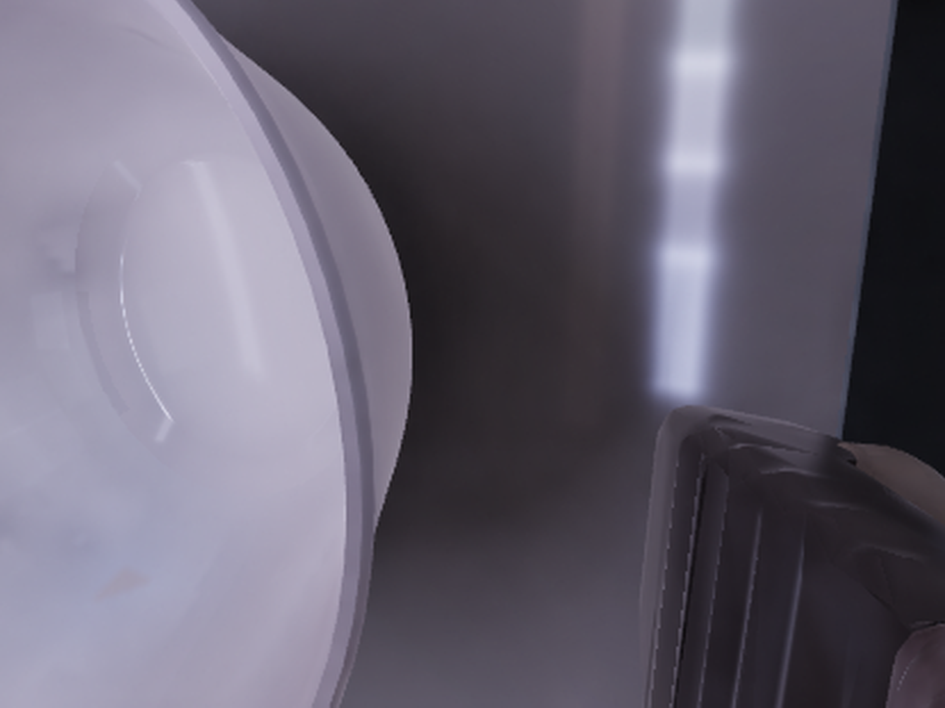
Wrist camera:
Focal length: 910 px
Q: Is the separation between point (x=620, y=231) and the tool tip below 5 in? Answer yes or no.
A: Yes.
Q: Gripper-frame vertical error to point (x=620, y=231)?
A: Up by 20 mm.
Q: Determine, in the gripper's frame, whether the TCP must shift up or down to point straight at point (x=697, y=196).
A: Up.
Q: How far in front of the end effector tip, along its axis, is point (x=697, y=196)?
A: Roughly 47 mm.
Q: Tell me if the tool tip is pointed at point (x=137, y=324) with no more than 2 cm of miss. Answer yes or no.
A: No.
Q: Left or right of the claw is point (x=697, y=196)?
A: Right.
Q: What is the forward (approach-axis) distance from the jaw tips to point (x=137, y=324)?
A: Roughly 88 mm.
